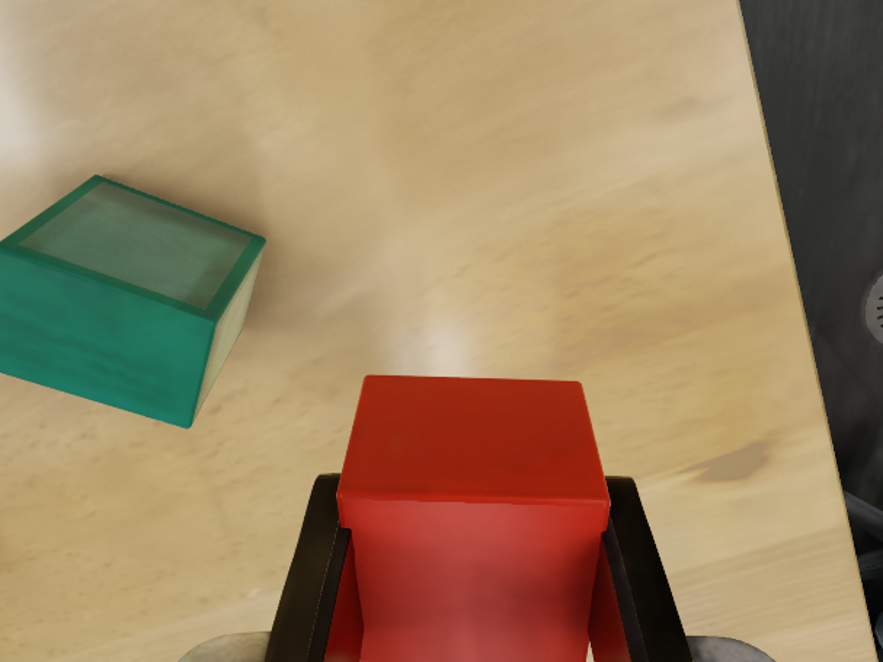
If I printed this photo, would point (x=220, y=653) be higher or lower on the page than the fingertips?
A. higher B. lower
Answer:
B
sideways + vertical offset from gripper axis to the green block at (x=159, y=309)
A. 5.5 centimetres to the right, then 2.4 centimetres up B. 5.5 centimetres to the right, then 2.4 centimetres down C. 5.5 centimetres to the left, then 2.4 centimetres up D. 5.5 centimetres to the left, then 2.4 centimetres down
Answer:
C
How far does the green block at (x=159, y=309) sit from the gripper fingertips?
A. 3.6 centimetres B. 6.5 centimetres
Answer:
B
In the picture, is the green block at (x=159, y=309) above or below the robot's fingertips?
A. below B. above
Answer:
B
